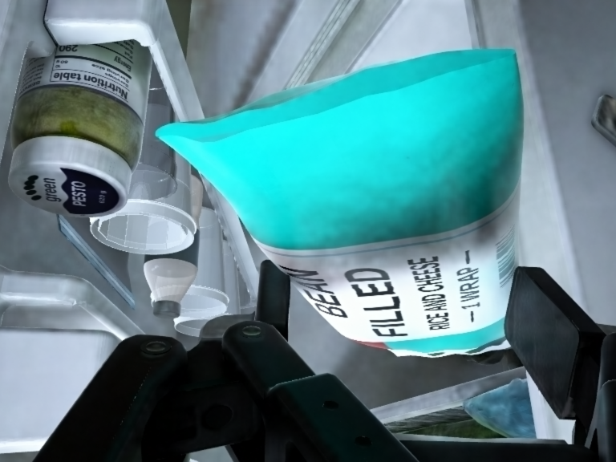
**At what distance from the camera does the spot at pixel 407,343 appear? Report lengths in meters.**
around 0.210m

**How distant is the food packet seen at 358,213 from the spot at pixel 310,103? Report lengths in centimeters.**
around 3.0cm

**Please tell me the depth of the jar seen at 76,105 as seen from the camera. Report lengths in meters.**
around 0.356m

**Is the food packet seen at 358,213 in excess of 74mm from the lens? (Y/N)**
Y

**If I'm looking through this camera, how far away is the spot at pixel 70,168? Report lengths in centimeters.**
around 34.9cm

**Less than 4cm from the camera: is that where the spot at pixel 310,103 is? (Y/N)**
N

